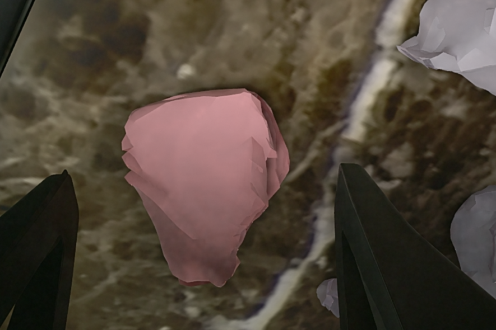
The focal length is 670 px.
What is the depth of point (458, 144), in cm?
16.7
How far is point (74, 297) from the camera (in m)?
0.201
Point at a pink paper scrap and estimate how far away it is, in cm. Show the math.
Pixel: (199, 137)
Endpoints: (178, 95), (239, 246)
Size in pixels = sqrt((239 - 178)^2 + (246 - 95)^2) = 163 px
Physical size: about 3.8 cm
Depth = focal length * physical size / size in pixels = 670 * 3.8 / 163 = 15.6 cm
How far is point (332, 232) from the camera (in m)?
0.185
